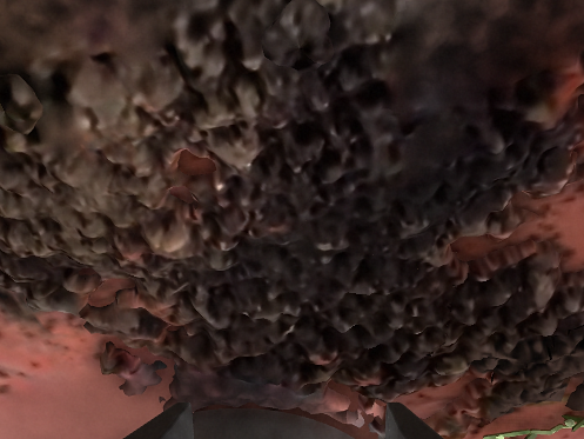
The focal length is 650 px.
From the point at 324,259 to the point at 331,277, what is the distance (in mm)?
11

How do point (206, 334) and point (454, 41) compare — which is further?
point (206, 334)

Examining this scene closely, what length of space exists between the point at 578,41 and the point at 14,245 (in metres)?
0.193

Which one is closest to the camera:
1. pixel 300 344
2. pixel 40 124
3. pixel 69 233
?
pixel 40 124

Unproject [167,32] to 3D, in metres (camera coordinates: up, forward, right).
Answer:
(0.053, 0.186, -0.035)

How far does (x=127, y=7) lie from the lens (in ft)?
0.599

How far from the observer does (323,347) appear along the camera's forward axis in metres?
0.252

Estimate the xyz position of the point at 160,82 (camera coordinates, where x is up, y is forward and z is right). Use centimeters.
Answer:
(4.0, 19.3, -3.9)

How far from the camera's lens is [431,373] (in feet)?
0.868

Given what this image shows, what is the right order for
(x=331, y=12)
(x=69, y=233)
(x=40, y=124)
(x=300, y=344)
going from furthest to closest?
(x=300, y=344)
(x=69, y=233)
(x=40, y=124)
(x=331, y=12)

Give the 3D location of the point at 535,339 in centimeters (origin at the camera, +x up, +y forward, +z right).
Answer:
(-4.7, 25.0, 9.5)

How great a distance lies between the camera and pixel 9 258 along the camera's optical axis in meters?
0.235

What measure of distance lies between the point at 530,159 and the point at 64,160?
0.150 metres

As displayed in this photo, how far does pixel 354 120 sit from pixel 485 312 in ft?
0.313

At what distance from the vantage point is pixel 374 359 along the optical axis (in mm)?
258

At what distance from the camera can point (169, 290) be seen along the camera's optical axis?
239 mm

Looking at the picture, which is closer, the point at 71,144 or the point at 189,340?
the point at 71,144

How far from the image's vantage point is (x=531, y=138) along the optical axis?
20.1 cm

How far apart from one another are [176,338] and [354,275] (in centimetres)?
7.9

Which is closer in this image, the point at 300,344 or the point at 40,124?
the point at 40,124

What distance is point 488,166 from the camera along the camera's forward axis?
0.677ft

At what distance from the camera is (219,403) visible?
282 millimetres

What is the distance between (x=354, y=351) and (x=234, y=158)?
9.6cm
